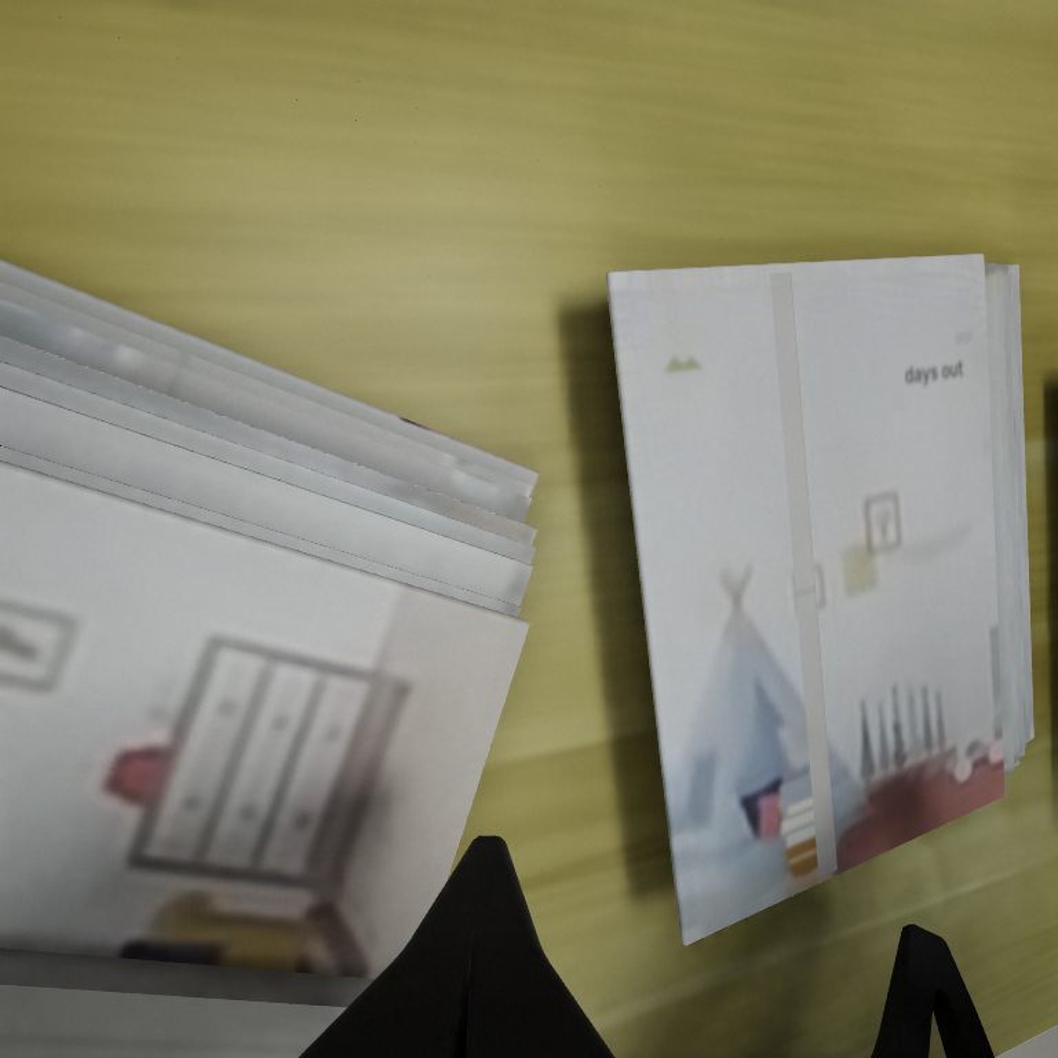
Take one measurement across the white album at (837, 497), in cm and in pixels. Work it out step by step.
Actual size ≈ 17.6 cm
Opposite edges: (811, 261), (878, 855)
Apparent size = √((878 − 811)² + (855 − 261)²) = 598 px
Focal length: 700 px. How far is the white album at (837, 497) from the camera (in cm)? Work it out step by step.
Depth = focal length × actual size ÷ apparent size = 700 × 17.6 ÷ 598 = 20.6 cm
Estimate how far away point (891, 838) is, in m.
0.217
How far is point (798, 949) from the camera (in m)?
0.240
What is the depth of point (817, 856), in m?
0.206
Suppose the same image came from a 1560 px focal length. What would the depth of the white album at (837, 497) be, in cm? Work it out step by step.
Depth = focal length × actual size ÷ apparent size = 1560 × 17.6 ÷ 598 = 45.9 cm
